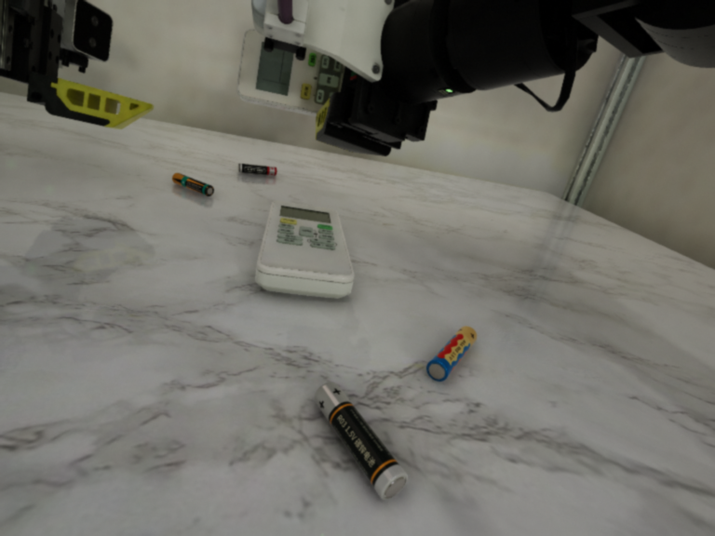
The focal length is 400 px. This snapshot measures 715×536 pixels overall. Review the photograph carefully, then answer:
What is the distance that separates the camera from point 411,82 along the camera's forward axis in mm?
232

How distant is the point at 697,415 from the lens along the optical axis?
7.62 inches

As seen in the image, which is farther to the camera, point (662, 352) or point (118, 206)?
point (118, 206)

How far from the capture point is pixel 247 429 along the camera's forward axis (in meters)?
0.134

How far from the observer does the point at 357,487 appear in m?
0.122

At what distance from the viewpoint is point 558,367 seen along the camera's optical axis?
0.209 meters

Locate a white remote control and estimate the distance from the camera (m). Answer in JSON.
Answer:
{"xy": [299, 226], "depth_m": 0.276}

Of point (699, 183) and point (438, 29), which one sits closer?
point (438, 29)

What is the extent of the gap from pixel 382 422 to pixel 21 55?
1.169 feet

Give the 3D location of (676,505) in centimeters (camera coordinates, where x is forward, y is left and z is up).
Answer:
(14.0, -11.3, -8.4)

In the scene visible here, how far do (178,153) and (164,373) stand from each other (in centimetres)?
41.0

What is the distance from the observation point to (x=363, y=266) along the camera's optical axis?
280 mm

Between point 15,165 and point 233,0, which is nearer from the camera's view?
point 15,165

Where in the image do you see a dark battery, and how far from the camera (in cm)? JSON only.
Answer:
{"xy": [370, 462], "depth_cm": 12.1}

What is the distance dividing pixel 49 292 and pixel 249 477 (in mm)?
136

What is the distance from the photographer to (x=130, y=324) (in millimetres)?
172

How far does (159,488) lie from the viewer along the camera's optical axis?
0.110m

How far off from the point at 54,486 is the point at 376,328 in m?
0.140

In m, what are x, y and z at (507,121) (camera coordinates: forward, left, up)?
(0.769, -0.292, 0.285)
